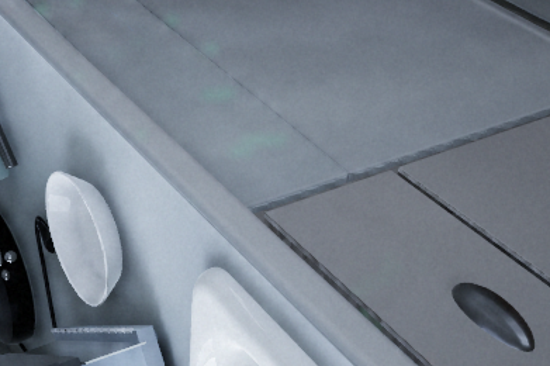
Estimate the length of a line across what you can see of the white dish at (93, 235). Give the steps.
True size ~ 14.3 cm
Opposite edges: (67, 173), (104, 302)
Apparent size = sqrt((104 - 67)**2 + (302 - 173)**2) = 134 px
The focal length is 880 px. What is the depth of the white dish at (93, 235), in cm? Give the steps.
Depth = focal length * true size / apparent size = 880 * 14.3 / 134 = 93.9 cm
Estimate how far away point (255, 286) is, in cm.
72.0
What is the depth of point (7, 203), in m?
1.272
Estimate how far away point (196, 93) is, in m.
0.982
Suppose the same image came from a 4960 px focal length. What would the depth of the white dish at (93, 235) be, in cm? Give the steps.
Depth = focal length * true size / apparent size = 4960 * 14.3 / 134 = 529.3 cm
